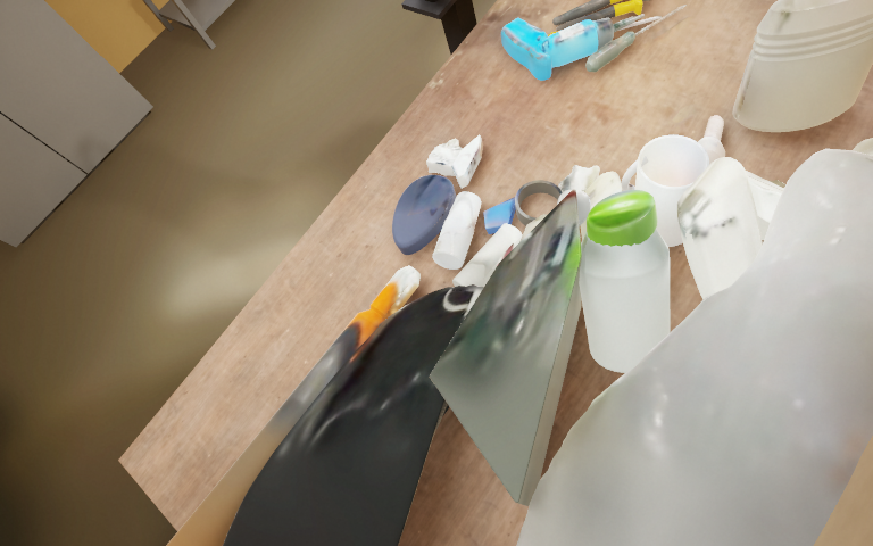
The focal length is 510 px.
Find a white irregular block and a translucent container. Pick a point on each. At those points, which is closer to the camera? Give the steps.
White irregular block: pixel (455, 163), depth ≈ 84.9 cm
Translucent container: pixel (628, 303), depth ≈ 57.2 cm
Compare the depths: 57.2 < 84.9
Closer: translucent container
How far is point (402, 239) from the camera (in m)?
0.811
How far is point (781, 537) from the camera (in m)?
0.361
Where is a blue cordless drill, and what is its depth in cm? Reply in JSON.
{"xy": [542, 49], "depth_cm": 88.7}
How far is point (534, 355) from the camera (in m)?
0.548
